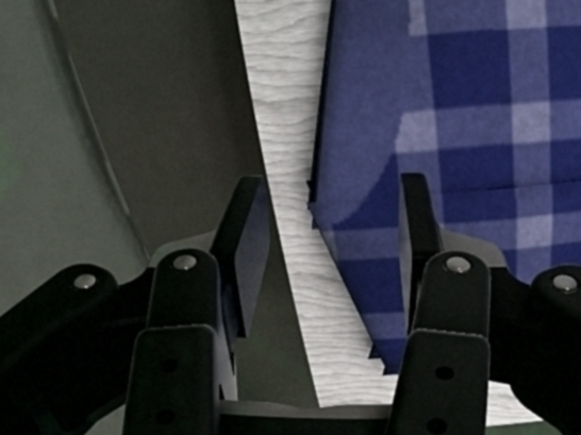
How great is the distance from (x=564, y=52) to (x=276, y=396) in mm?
335

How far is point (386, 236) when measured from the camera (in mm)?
204

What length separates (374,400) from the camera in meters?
0.273

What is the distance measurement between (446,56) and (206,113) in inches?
6.75

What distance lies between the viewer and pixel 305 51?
7.57 inches

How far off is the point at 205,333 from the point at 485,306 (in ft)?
0.143

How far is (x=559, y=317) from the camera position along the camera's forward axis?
0.083m

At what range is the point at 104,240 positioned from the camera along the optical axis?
33.6 centimetres

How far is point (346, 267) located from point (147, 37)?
0.177m

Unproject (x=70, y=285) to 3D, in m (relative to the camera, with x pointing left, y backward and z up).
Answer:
(0.040, -0.098, -0.013)

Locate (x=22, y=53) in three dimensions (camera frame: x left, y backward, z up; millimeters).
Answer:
(148, -277, 85)

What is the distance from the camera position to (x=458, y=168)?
0.619 feet

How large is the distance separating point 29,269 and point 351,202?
0.171 m

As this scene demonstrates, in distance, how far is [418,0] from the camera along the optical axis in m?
0.168

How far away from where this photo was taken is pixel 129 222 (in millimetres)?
366

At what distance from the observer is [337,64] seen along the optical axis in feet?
0.598

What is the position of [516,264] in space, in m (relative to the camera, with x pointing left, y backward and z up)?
(-0.084, -0.199, -0.019)

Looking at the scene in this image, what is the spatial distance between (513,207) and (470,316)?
0.118 m
